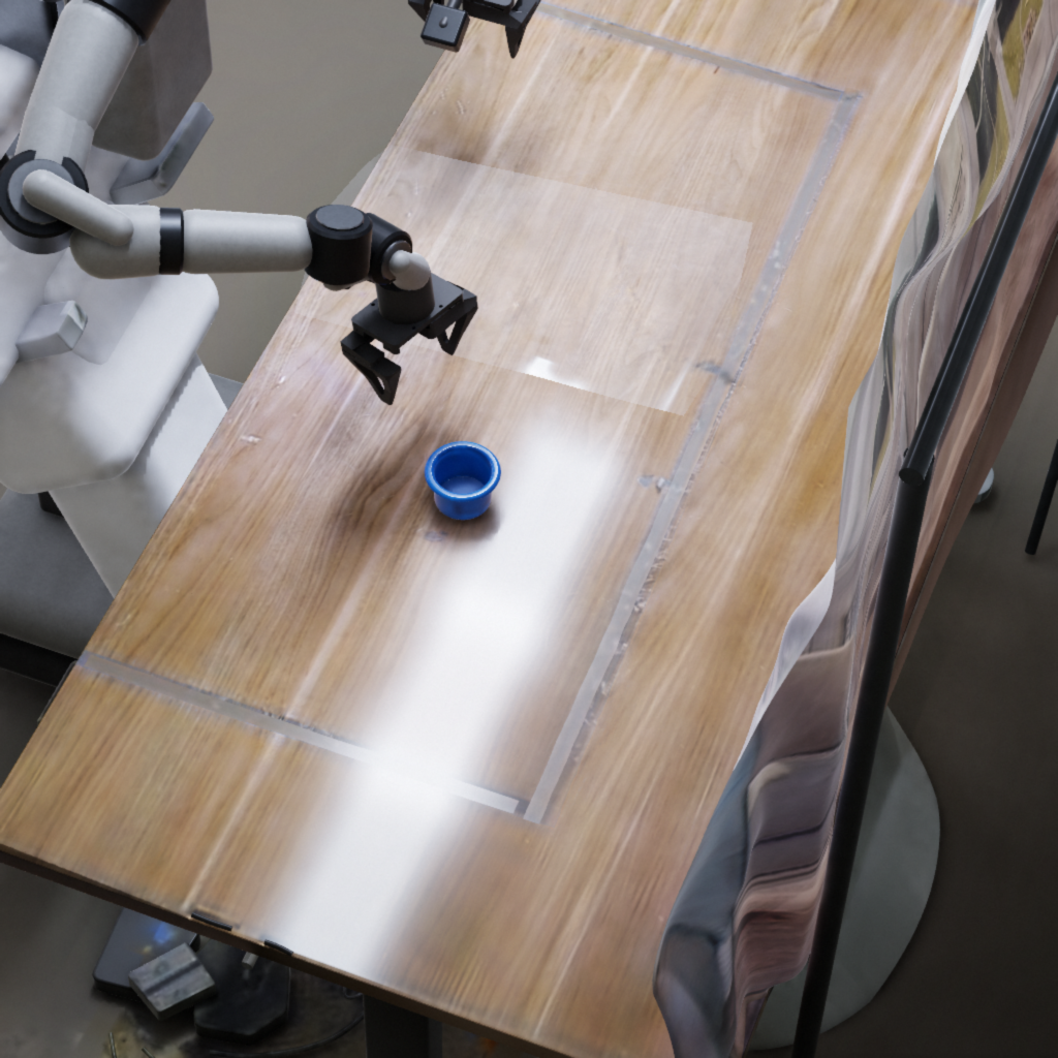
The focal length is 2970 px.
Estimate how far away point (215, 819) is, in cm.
283.7
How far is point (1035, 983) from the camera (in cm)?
372.8
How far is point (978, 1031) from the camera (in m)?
3.69
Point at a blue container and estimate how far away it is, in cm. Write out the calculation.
Position in the image: (457, 491)
Edges: (445, 515), (474, 443)
Size in the image = sqrt((474 - 445)**2 + (515 - 443)**2) = 78 px
Actual size ~ 8.0 cm
Distance = focal length * actual size / size in the image = 2970 * 8.0 / 78 = 304.6 cm
